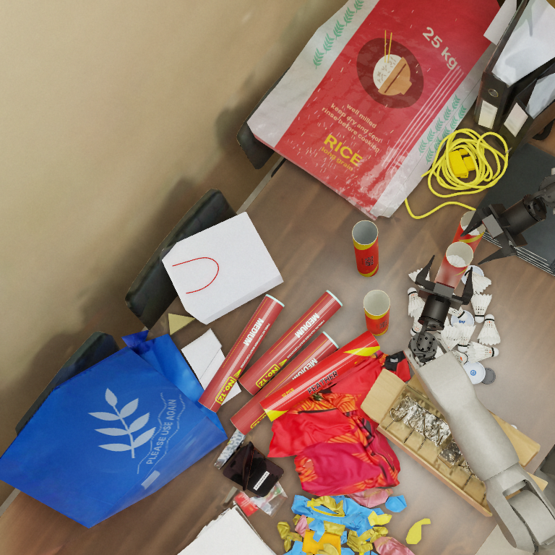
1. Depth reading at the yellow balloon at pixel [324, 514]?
In this image, the depth of the yellow balloon at pixel [324, 514] is roughly 5.6 feet.
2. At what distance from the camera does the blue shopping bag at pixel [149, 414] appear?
The depth of the blue shopping bag at pixel [149, 414] is 5.4 feet.
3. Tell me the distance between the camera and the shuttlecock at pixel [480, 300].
Along the camera's viewing axis, the shuttlecock at pixel [480, 300] is 5.7 feet out.
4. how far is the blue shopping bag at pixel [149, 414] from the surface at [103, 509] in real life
The distance of the surface at [103, 509] from the blue shopping bag at pixel [149, 414] is about 0.8 feet.
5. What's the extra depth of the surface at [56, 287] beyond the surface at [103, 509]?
The distance from the camera to the surface at [56, 287] exceeds that to the surface at [103, 509] by 1.1 feet.
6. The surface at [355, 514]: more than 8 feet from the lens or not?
No.
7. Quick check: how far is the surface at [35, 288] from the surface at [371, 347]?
Measured in 3D, the distance from the surface at [35, 288] to the surface at [371, 347] is 3.1 feet.
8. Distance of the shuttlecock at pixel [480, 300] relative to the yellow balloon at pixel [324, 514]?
Going straight from the yellow balloon at pixel [324, 514] to the shuttlecock at pixel [480, 300] covers 2.2 feet.
